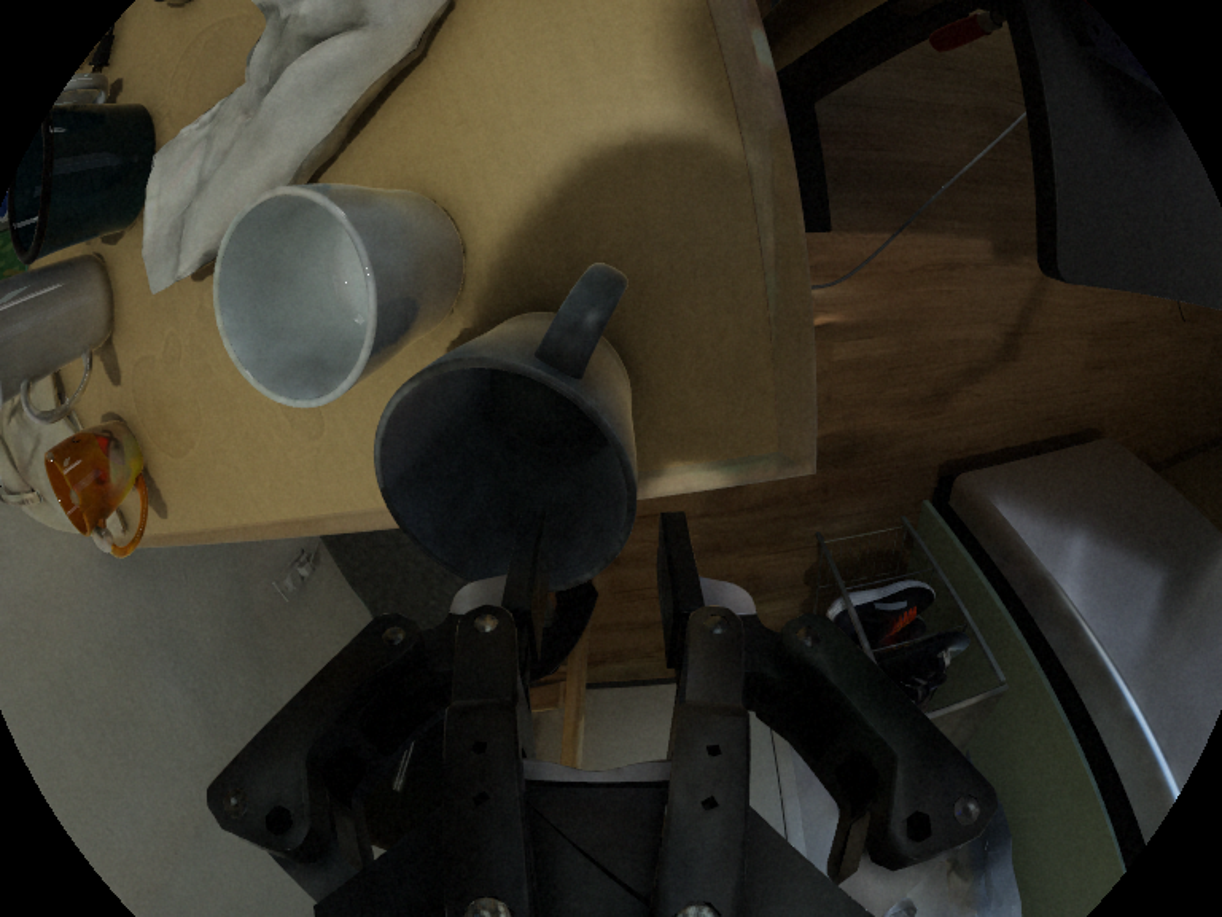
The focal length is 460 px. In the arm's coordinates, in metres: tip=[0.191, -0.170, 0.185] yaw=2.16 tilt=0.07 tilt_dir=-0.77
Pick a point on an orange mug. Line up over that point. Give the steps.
Orange mug: at (110, 475)
Spot straight below the gripper: (620, 410)
Gap right in the picture ≈ -0.429 m
Gap up in the picture ≈ -0.035 m
Picture right, in the arm's axes = (cos(yaw), sin(yaw)) = (cos(2.16), sin(2.16)) = (-0.556, 0.831)
Picture up, in the arm's axes = (-sin(yaw), cos(yaw)) = (-0.831, -0.556)
Move = gap right × picture right + gap up × picture up = -0.429 × (-0.556, 0.831) + (-0.035) × (-0.831, -0.556) = (0.268, -0.337) m
Target = tip + move = (0.191, -0.170) + (0.268, -0.337) = (0.459, -0.507) m
Length of the move = √(0.268² + (-0.337)²) = 0.431 m
Already lined up (within 0.02 m)? 0.431 ≥ 0.02, so no
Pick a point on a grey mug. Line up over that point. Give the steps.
Grey mug: at (559, 444)
Spot straight below the gripper: (620, 410)
Gap right in the picture ≈ -0.031 m
Gap up in the picture ≈ -0.021 m
Picture right, in the arm's axes = (cos(yaw), sin(yaw)) = (cos(2.16), sin(2.16)) = (-0.556, 0.831)
Picture up, in the arm's axes = (-sin(yaw), cos(yaw)) = (-0.831, -0.556)
Move = gap right × picture right + gap up × picture up = -0.031 × (-0.556, 0.831) + (-0.021) × (-0.831, -0.556) = (0.035, -0.014) m
Target = tip + move = (0.191, -0.170) + (0.035, -0.014) = (0.226, -0.184) m
Length of the move = √(0.035² + (-0.014)²) = 0.038 m
Already lined up (within 0.02 m)? 0.038 ≥ 0.02, so no
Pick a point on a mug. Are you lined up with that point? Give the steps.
Mug: at (285, 317)
Spot straight below the gripper: (620, 410)
Gap right in the picture ≈ -0.139 m
Gap up in the picture ≈ 0.062 m
Picture right, in the arm's axes = (cos(yaw), sin(yaw)) = (cos(2.16), sin(2.16)) = (-0.556, 0.831)
Picture up, in the arm's axes = (-sin(yaw), cos(yaw)) = (-0.831, -0.556)
Move = gap right × picture right + gap up × picture up = -0.139 × (-0.556, 0.831) + 0.062 × (-0.831, -0.556) = (0.026, -0.150) m
Target = tip + move = (0.191, -0.170) + (0.026, -0.150) = (0.217, -0.320) m
Length of the move = √(0.026² + (-0.150)²) = 0.152 m
Lined up (within 0.02 m)? 0.152 ≥ 0.02, so no
